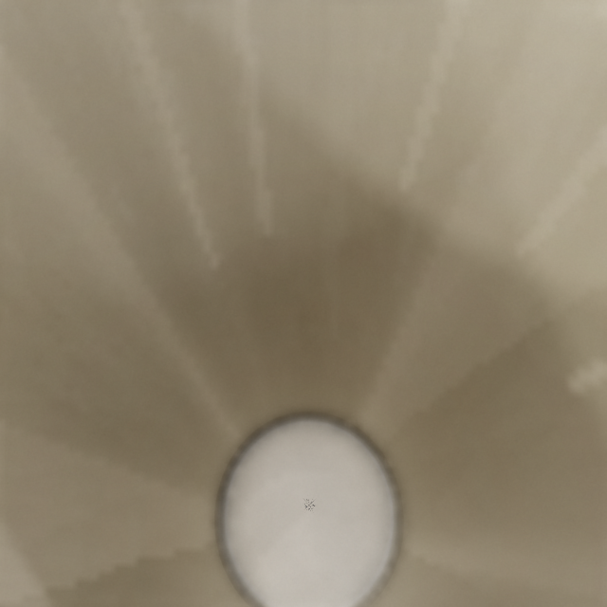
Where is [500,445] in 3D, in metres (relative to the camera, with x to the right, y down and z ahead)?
(0.036, 0.026, 0.064)

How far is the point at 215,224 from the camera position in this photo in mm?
58

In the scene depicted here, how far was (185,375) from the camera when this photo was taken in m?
0.077

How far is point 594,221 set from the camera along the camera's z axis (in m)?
0.040

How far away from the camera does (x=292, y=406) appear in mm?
126

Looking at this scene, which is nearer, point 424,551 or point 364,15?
point 364,15

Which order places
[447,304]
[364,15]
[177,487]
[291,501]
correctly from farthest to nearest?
[291,501] > [177,487] > [447,304] > [364,15]

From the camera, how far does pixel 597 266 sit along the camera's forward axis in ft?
0.137

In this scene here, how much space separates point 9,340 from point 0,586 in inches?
1.00

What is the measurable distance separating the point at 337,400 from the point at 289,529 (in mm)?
43

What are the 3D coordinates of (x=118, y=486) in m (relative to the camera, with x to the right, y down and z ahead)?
(-0.033, 0.032, 0.062)

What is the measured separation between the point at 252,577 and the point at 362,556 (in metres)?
0.034

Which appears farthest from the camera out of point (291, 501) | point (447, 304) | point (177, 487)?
point (291, 501)

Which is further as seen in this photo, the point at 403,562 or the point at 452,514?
the point at 403,562

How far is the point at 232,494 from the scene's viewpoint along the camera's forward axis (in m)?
0.119

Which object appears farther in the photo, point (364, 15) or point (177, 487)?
point (177, 487)

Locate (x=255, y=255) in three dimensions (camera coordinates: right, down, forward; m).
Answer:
(-0.009, -0.009, 0.066)

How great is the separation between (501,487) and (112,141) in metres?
0.082

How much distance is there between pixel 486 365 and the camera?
6.4 cm

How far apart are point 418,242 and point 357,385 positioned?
0.058 meters

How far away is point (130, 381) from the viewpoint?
0.205 feet

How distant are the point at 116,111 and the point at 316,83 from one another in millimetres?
24

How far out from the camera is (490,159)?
0.148 ft
